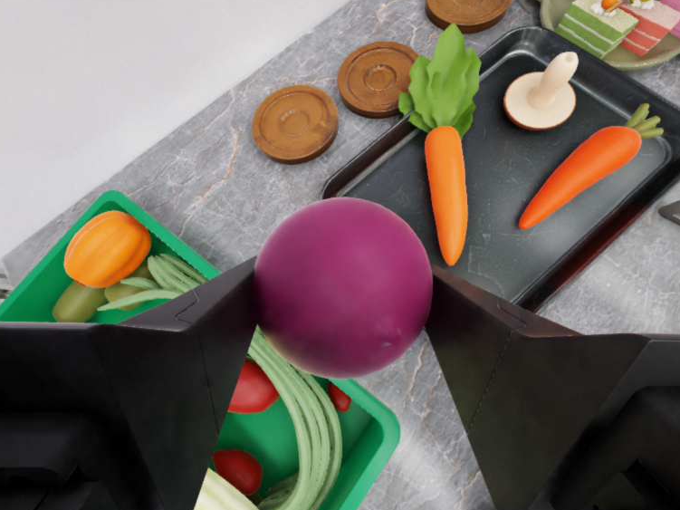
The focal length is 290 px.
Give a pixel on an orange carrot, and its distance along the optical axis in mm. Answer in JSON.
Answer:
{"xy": [434, 83], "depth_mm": 300}

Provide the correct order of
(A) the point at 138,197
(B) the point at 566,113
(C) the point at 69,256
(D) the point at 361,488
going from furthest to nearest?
(A) the point at 138,197 → (B) the point at 566,113 → (C) the point at 69,256 → (D) the point at 361,488

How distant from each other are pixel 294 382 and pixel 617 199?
1.202 feet

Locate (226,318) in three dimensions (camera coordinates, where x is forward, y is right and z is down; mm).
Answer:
(72, -29, 16)

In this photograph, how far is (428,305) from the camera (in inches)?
3.56

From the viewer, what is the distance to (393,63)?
0.366 metres

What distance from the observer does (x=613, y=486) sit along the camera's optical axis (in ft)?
0.145

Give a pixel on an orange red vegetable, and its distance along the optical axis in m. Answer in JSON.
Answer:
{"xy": [609, 158], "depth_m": 0.271}

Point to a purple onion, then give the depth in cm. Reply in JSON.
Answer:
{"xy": [368, 278], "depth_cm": 7.5}

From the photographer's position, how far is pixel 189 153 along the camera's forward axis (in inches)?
14.90

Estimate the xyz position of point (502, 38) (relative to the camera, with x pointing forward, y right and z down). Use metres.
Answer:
(0.338, 0.192, -0.254)

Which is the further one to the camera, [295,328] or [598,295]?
[598,295]

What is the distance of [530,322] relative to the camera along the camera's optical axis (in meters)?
0.067

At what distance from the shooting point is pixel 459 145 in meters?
0.298

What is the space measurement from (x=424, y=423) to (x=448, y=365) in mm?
223

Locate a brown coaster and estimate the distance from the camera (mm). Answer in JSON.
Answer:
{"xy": [282, 133], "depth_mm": 358}

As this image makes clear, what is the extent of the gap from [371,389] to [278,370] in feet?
0.324

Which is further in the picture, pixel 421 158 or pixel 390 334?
pixel 421 158

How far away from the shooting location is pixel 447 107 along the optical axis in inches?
11.99

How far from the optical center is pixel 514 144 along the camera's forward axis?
0.325m

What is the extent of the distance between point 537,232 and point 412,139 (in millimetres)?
170

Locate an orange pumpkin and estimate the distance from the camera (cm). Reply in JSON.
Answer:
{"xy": [89, 264], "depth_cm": 26.2}
